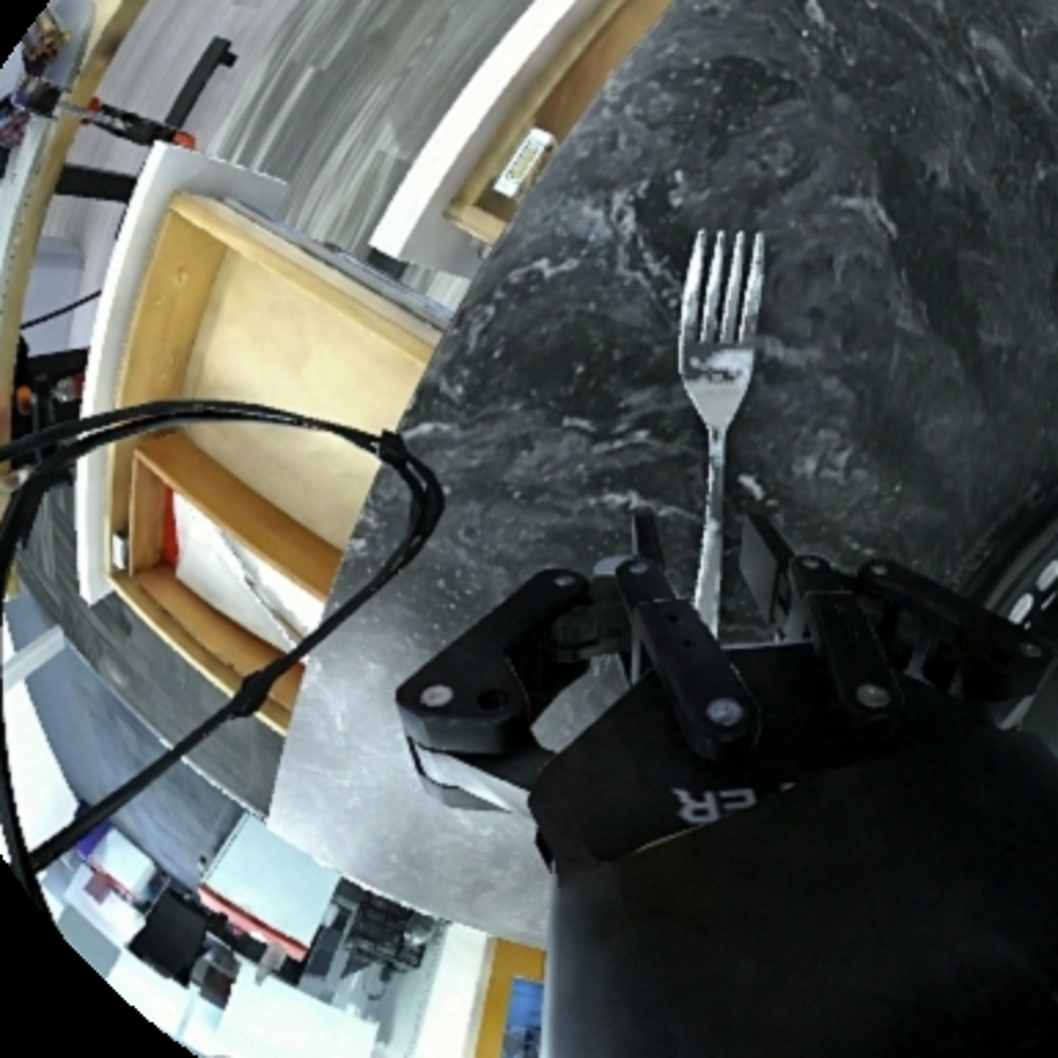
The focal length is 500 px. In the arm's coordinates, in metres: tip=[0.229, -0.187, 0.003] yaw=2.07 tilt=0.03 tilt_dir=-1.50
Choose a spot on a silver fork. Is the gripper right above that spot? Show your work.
Silver fork: at (699, 364)
Spot straight below the gripper: (690, 517)
Gap right in the image: about 0.000 m
Gap up in the image: about 0.059 m
Image right, in the arm's axes = (cos(yaw), sin(yaw)) = (cos(2.07), sin(2.07)) = (-0.479, 0.878)
Image up, in the arm's axes = (-sin(yaw), cos(yaw)) = (-0.878, -0.479)
Move = gap right * image right + gap up * image up = 0.000 * (-0.479, 0.878) + 0.059 * (-0.878, -0.479) = (-0.052, -0.028) m
Goal = tip + move = (0.229, -0.187) + (-0.052, -0.028) = (0.177, -0.215) m
Distance to move = sqrt((-0.052)^2 + (-0.028)^2) = 0.059 m
Lined up (within 0.02 m)? 0.059 >= 0.02, so no
